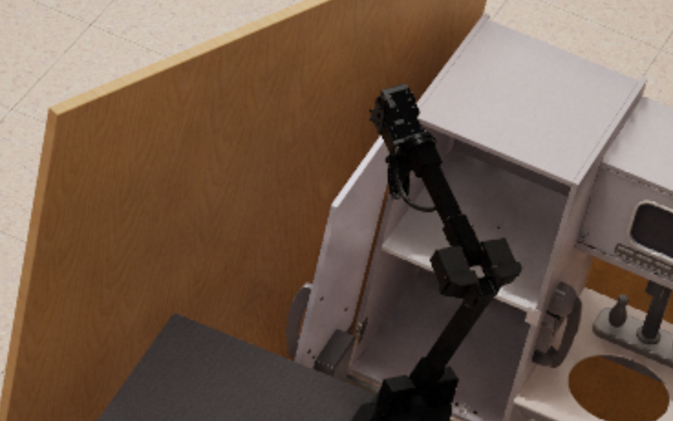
- depth of the gray toy phone handset at x=553, y=356: 4.8 m.
- viewer distance to the microwave door at x=661, y=218: 4.7 m.
- distance camera to the fridge door at x=346, y=226: 4.6 m.
- the microwave door at x=661, y=218 ↔ the gray toy phone handset at x=553, y=356 distance: 0.3 m.
- the spot at x=342, y=216 → the spot at x=437, y=35 length: 0.4 m.
